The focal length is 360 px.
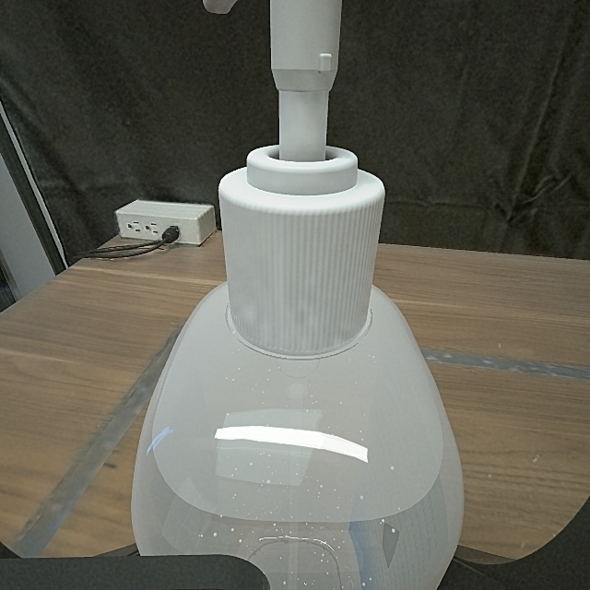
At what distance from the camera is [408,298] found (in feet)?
1.50

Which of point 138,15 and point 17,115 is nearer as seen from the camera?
point 138,15

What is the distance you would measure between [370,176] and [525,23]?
0.53m

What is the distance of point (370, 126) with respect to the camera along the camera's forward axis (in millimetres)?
508

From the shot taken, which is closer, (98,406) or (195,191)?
(98,406)

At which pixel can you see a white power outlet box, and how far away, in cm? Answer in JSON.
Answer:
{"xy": [177, 219], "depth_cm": 55.5}

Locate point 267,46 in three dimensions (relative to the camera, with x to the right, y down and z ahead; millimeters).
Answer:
(-35, -323, 475)

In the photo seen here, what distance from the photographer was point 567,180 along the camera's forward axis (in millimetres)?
507

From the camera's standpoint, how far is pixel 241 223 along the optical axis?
0.196ft

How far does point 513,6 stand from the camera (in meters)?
0.42

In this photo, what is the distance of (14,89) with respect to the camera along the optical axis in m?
0.55

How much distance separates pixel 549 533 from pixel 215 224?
559 millimetres

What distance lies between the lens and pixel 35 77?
0.53 m

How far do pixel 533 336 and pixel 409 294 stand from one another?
0.14 metres

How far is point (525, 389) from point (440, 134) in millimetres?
348

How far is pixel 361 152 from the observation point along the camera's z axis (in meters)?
0.53

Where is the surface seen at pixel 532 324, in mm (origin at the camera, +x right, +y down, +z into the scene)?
(269, 33, 414)

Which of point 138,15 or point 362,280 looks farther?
point 138,15
